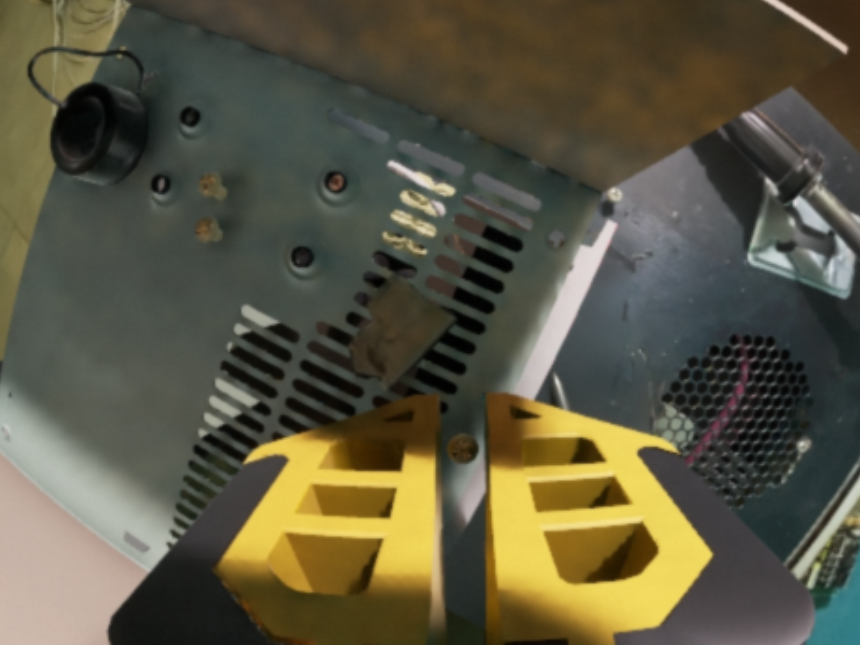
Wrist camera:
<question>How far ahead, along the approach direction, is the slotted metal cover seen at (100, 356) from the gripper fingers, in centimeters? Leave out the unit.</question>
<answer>2.1</answer>
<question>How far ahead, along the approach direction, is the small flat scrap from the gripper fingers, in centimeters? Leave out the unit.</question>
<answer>2.0</answer>
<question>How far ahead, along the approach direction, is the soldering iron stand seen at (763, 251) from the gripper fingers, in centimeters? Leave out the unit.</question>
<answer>10.2</answer>
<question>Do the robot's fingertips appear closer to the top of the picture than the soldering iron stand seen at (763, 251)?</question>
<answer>no</answer>
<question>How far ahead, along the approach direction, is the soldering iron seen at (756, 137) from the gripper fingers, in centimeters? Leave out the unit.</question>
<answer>10.1</answer>
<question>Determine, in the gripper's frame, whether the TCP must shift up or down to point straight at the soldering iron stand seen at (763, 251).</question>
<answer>down</answer>
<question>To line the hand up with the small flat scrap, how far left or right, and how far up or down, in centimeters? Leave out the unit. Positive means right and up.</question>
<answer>-1.4, +0.1</answer>
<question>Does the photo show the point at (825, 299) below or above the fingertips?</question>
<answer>above</answer>
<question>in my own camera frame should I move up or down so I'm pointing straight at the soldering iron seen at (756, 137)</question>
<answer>up</answer>
